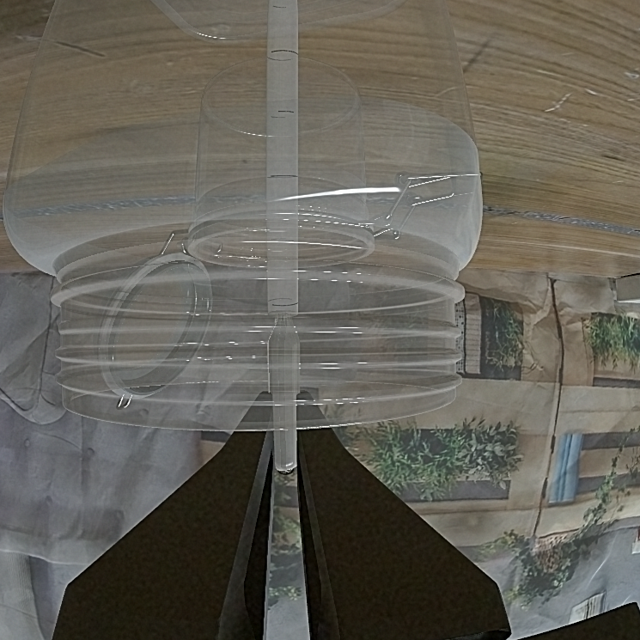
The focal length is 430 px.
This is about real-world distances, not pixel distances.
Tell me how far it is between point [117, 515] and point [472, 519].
The distance from point [117, 515] to point [472, 519] is 53.7 cm.
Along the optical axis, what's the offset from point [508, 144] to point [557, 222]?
The offset in depth of point [557, 222] relative to point [508, 144] is 14.9 cm.
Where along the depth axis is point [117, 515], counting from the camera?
The distance from the camera to point [117, 515] is 54.1 cm.
